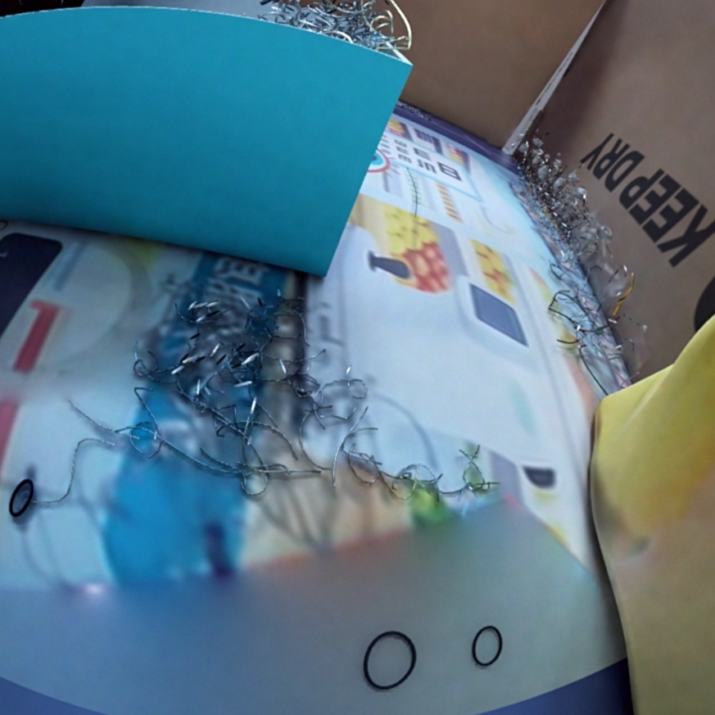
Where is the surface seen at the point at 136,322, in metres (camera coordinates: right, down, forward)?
(-0.082, -0.014, 0.128)

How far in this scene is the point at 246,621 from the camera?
8.6cm

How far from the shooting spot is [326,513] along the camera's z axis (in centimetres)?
11.5

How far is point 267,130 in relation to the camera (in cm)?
11.9

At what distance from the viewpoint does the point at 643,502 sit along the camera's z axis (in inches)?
4.77

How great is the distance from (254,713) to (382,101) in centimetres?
19.1

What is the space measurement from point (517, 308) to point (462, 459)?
13.8cm

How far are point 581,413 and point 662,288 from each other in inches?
6.40

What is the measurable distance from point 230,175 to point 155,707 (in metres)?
0.176

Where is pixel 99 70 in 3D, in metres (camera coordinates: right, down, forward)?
(-0.087, -0.100, 0.086)

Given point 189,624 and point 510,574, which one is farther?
point 510,574

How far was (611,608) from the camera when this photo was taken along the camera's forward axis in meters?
0.129

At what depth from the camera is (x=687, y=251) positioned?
234 millimetres

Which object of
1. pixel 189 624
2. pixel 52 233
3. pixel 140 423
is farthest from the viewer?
pixel 52 233

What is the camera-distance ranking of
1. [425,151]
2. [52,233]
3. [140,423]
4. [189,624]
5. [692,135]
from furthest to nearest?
[425,151]
[692,135]
[52,233]
[140,423]
[189,624]

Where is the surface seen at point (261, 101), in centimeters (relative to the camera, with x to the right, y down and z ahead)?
(-3.2, -8.8, 11.0)

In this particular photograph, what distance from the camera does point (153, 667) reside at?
0.220 feet

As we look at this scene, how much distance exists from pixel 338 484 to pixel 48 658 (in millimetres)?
106

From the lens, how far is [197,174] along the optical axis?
130mm

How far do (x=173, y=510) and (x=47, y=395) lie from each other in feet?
0.190

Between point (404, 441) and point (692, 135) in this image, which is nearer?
point (404, 441)

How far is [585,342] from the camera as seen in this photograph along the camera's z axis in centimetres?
26.4

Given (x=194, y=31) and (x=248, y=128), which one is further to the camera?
(x=248, y=128)
